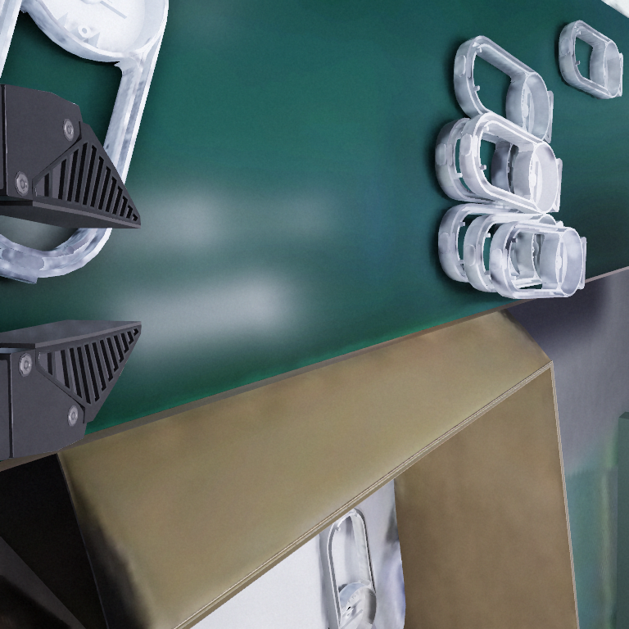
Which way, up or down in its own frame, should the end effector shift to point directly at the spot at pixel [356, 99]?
For pointing at the spot at pixel [356, 99], the required vertical shift in the gripper frame is up.
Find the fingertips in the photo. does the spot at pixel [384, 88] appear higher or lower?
The spot at pixel [384, 88] is higher in the photo.
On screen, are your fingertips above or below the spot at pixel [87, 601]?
In the photo, the fingertips are above the spot at pixel [87, 601].
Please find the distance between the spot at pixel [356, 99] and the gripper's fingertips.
That's about 24.5 centimeters.
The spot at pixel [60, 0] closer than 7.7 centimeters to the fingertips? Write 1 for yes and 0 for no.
0
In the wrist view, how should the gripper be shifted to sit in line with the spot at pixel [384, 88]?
Shift 10.6 centimeters to the right and 13.0 centimeters up.
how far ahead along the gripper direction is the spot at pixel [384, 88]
I'd say 22.0 centimeters.
